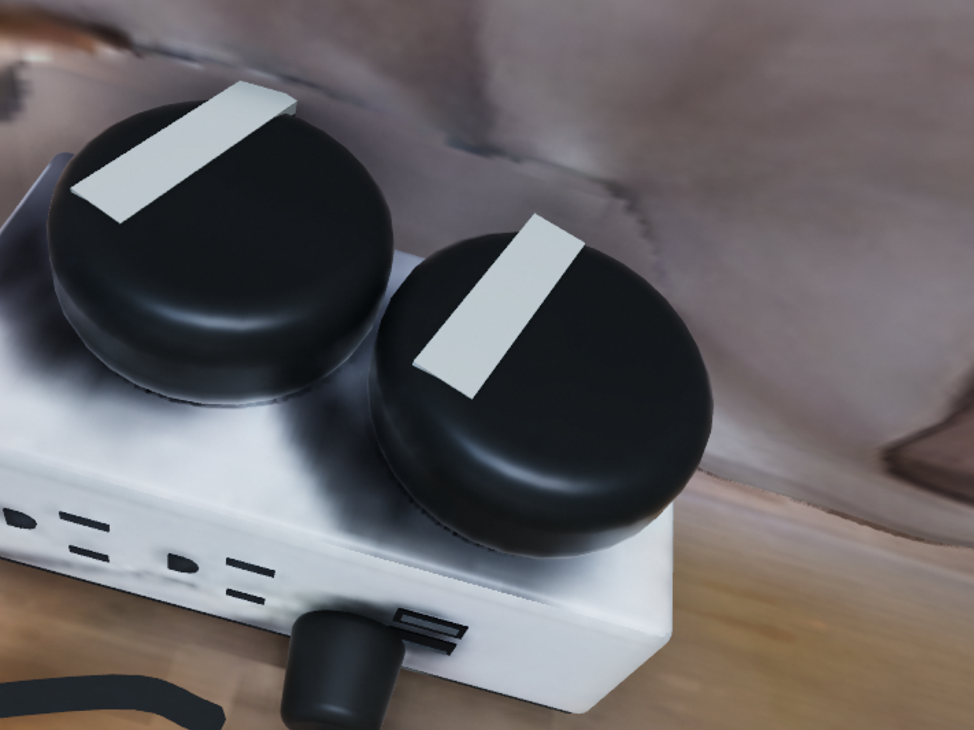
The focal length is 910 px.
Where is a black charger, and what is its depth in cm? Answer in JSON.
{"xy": [218, 252], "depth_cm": 14.9}
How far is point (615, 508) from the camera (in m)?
0.14
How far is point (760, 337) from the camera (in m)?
0.19
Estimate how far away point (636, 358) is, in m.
0.15
